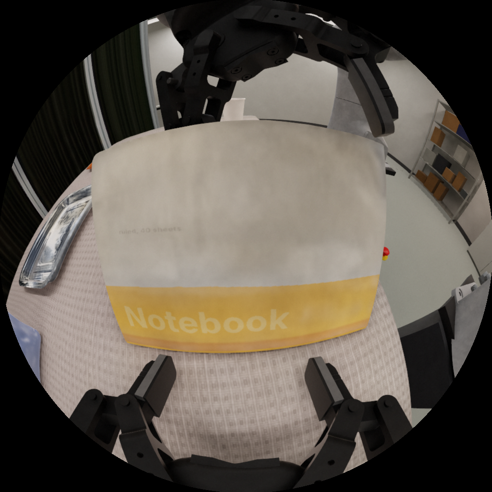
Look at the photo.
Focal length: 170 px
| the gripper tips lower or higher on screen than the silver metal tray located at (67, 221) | lower |
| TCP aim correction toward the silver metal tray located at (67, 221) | 35.8 centimetres left / 11.1 centimetres up |
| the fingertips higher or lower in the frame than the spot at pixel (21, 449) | higher |
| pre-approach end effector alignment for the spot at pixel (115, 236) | 8.1 centimetres left / 8.2 centimetres up |
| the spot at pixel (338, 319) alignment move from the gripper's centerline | 7.3 centimetres right / 1.9 centimetres up |
